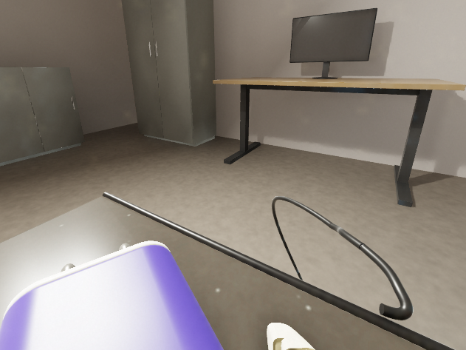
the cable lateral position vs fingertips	Right 5.5 centimeters.
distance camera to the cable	7.8 centimeters.
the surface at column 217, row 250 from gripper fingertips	4.3 centimeters.
